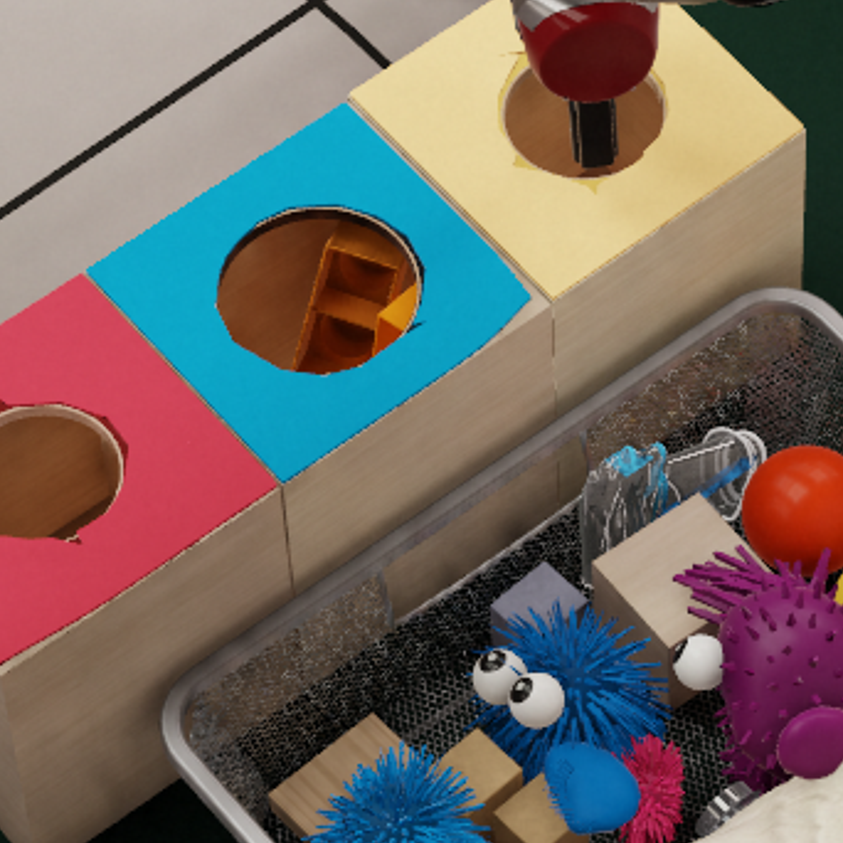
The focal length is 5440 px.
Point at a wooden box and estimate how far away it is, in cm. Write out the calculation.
Position in the image: (319, 444)
Edges: (215, 416), (487, 240)
Size in the image = sqrt((487 - 215)^2 + (416 - 240)^2) = 324 px
Physical size ≈ 12.8 cm
Depth = focal length * physical size / size in the image = 5440 * 12.8 / 324 = 214.9 cm
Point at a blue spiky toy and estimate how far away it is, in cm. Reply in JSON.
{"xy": [590, 696], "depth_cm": 207.7}
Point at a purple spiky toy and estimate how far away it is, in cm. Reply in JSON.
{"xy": [775, 671], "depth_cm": 206.2}
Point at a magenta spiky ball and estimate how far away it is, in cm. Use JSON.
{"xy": [666, 767], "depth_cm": 207.6}
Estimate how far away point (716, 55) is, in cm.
214.3
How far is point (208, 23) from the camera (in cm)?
327.2
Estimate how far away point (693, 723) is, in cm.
213.7
